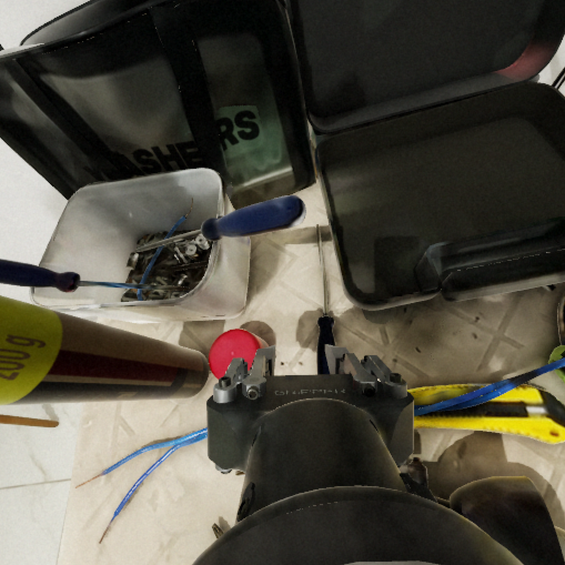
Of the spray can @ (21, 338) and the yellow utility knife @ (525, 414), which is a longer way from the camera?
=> The yellow utility knife.
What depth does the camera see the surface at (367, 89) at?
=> 337 millimeters.
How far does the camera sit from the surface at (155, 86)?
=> 227 millimeters.
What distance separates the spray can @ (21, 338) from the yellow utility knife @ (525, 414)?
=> 351 millimeters.
